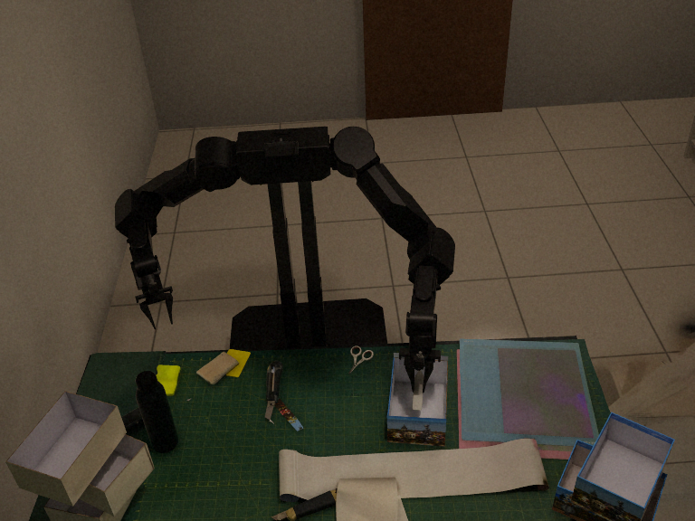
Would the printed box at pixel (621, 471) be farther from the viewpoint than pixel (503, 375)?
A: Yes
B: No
B
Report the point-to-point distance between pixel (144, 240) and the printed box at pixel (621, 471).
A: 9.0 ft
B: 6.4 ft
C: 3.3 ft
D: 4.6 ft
D
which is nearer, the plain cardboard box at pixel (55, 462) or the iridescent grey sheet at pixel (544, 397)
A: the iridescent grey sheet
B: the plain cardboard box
B
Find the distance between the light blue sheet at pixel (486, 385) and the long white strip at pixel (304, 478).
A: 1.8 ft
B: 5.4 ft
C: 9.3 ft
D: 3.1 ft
A
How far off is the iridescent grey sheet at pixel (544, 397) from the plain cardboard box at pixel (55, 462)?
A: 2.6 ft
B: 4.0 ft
B
